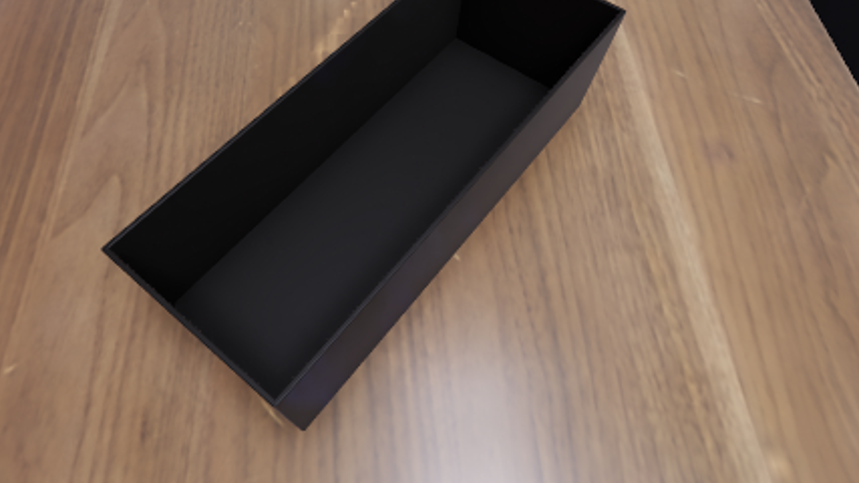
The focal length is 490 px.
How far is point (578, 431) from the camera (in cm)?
17.9
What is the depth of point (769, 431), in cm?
17.8
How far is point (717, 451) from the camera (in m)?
0.176
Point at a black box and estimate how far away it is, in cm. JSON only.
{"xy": [252, 246], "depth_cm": 21.1}
